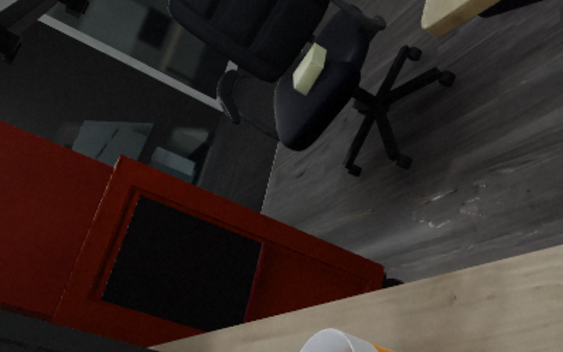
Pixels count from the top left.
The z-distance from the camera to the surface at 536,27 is 1.68 m.
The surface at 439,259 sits 1.63 m from the camera.
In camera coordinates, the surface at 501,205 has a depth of 1.48 m.
